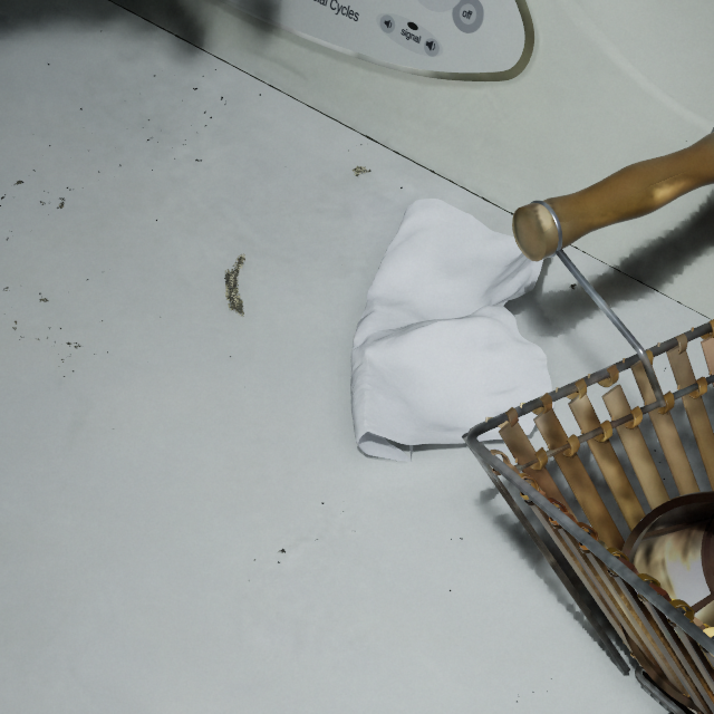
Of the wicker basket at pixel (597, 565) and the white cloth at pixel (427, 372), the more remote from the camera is the white cloth.
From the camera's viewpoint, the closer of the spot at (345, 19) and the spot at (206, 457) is the spot at (206, 457).
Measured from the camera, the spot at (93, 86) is 116.0 cm away.
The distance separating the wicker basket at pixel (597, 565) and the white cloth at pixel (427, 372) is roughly 19.7 cm.
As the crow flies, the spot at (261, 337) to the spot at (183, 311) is 4.0 cm.
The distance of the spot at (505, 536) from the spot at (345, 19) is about 32.5 cm.
